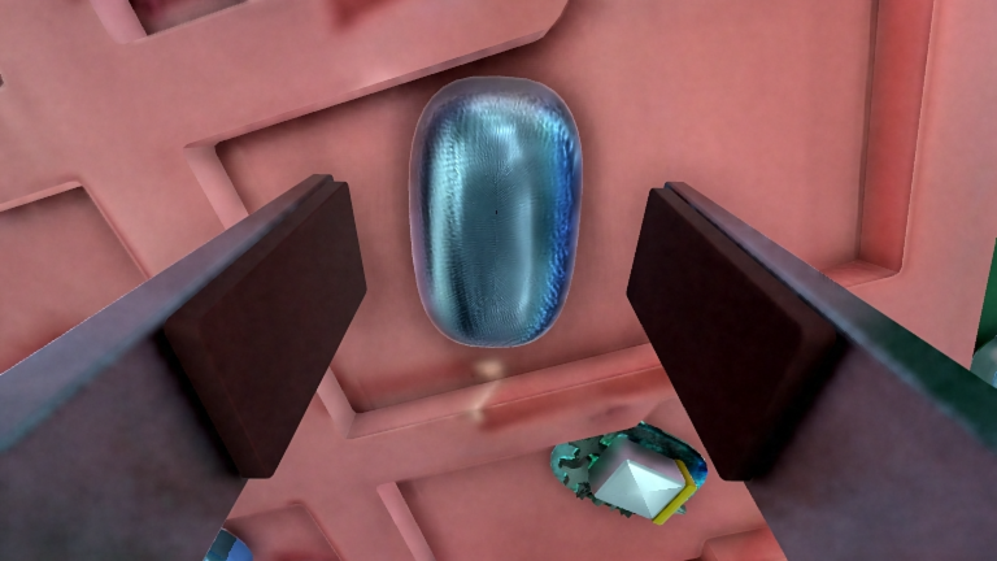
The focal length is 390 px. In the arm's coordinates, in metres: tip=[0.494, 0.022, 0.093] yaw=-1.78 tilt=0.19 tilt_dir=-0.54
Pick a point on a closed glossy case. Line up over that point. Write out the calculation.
Closed glossy case: at (527, 140)
Going straight down, the gripper lands at: (496, 235)
Gap right in the image ≈ 0.005 m
Gap up in the image ≈ 0.018 m
Image right, in the arm's axes = (cos(yaw), sin(yaw)) = (cos(-1.78), sin(-1.78)) = (-0.208, -0.978)
Image up, in the arm's axes = (-sin(yaw), cos(yaw)) = (0.978, -0.208)
Move = gap right × image right + gap up × image up = 0.005 × (-0.208, -0.978) + 0.018 × (0.978, -0.208) = (0.017, -0.009) m
Target = tip + move = (0.494, 0.022) + (0.017, -0.009) = (0.511, 0.013) m
Length of the move = √(0.017² + (-0.009)²) = 0.019 m
Lined up already (within 0.02 m)? 0.019 < 0.02, so yes
